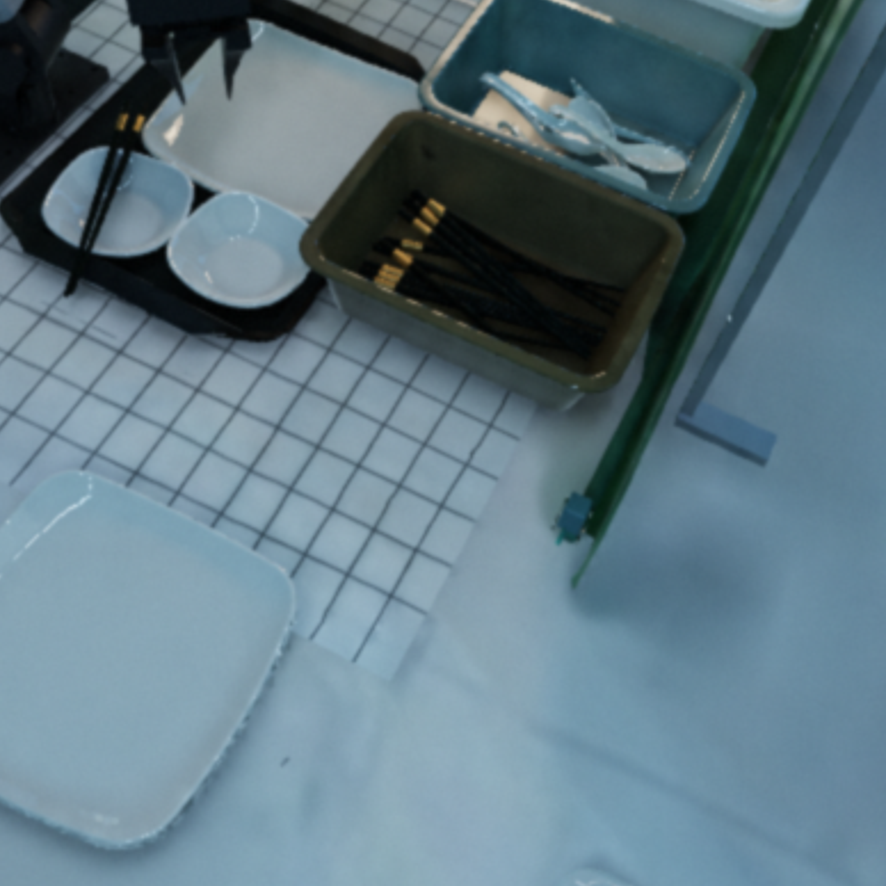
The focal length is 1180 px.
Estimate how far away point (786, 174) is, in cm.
129.6
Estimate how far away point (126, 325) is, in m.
1.063
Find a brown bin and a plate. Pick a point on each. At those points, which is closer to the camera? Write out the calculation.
Brown bin: pixel (393, 163), depth ≈ 113.2 cm
Plate: pixel (124, 619), depth ≈ 88.9 cm
Depths: 88.9 < 113.2
Closer to the camera: plate
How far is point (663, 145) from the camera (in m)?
1.262
